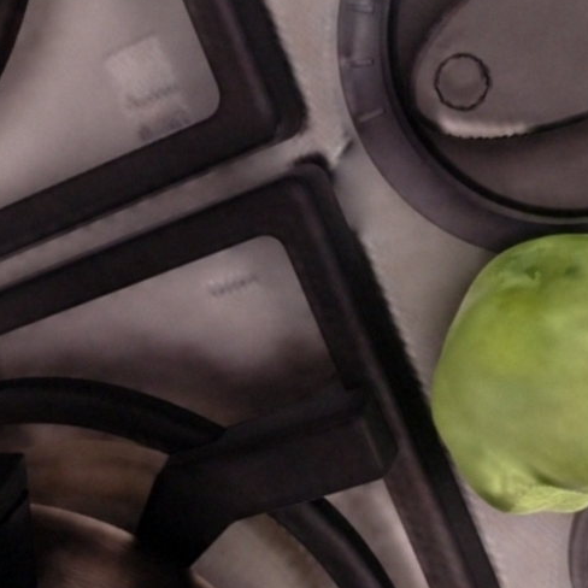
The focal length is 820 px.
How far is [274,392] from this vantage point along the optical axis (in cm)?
12.6

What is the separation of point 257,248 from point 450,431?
0.039m

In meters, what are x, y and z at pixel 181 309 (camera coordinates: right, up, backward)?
(-0.017, -0.002, -0.126)

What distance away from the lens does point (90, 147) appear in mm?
122

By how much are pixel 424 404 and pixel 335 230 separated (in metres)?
0.030

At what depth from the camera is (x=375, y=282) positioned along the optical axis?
11.8 centimetres

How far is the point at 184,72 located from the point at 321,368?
0.047m

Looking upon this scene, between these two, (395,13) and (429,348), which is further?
(429,348)

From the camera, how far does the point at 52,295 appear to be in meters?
0.118

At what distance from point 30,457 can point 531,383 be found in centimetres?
8.6

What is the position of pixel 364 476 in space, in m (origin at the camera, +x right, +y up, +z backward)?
(0.009, -0.023, -0.105)

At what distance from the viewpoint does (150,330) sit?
0.128 m

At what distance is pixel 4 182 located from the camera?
0.417 ft

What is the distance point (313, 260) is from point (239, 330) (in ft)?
0.071

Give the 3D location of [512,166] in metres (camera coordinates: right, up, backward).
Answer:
(0.026, 0.015, -0.098)

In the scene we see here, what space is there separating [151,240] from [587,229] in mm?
59

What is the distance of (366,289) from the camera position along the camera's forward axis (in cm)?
11.4

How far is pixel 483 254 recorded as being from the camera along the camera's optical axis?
0.114m

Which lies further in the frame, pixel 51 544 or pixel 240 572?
pixel 240 572

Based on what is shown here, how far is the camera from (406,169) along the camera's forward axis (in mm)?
111
